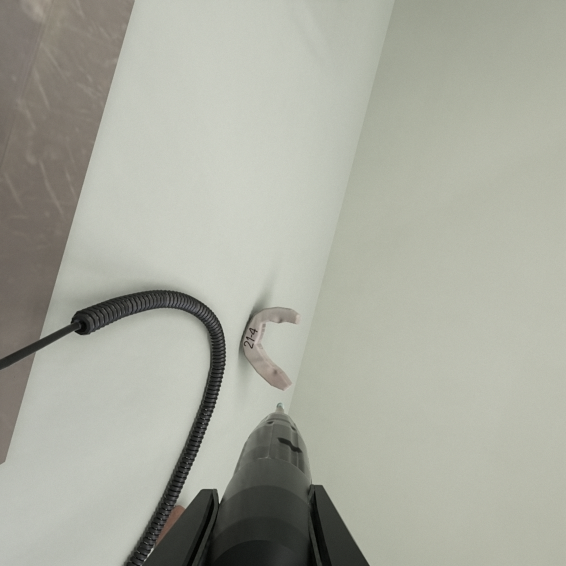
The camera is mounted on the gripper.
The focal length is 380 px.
the point at (172, 297) → the point at (468, 459) length (cm) ... 33.0
the point at (480, 478) → the black coiled cord near (116, 311) length (cm) ... 37.0
further back: the point at (480, 478) or the point at (275, 448) ... point at (480, 478)
the black coiled cord near (116, 311) depth value (cm) ... 16.9
the point at (539, 396) distance to camera (cm) ... 34.4
